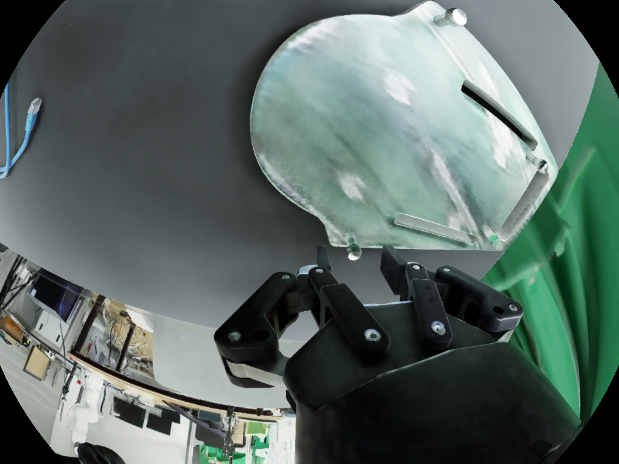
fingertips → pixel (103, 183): 239 millimeters
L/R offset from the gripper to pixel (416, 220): Right by 59 millimeters
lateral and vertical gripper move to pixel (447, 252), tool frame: Right by 117 millimeters, down by 19 millimeters
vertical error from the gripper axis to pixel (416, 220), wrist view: Up by 23 millimeters
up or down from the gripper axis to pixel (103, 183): Up
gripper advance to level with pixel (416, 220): 22 millimeters
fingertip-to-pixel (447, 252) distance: 128 millimeters
